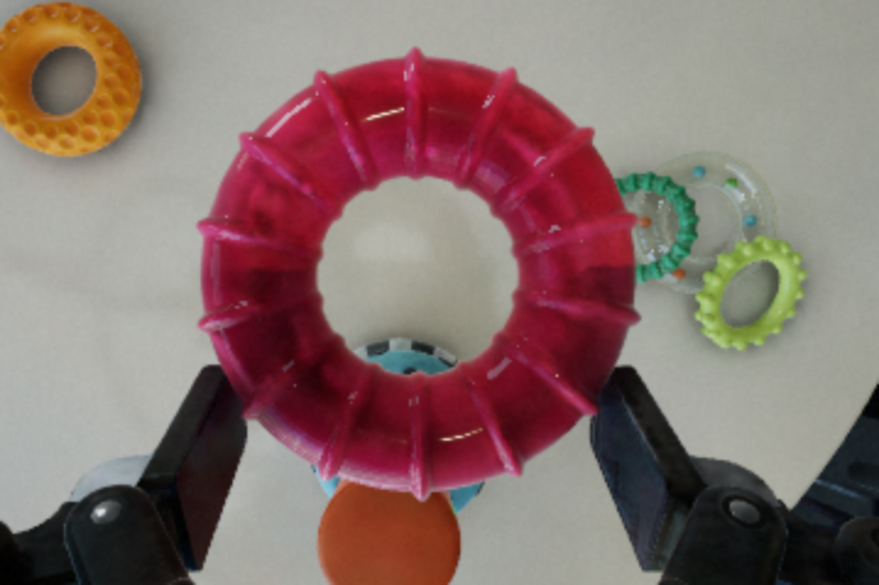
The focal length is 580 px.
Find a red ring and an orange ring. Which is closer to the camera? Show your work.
Red ring: at (432, 449), depth ≈ 11.4 cm
Orange ring: at (62, 18), depth ≈ 33.2 cm
Depths: 11.4 < 33.2
Closer to the camera: red ring
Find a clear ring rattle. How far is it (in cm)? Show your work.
Location: (738, 182)
Edge pixels: (689, 152), (758, 237)
Size in the image = √((758 − 689)² + (237 − 152)²) = 109 px
Real size ≈ 6.3 cm
Depth = focal length × real size / size in the image = 580 × 6.3 / 109 = 33.5 cm
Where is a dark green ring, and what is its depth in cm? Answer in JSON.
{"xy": [686, 241], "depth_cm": 31.9}
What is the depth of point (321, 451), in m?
0.12
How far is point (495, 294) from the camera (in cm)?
35.4
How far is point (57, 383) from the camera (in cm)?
35.5
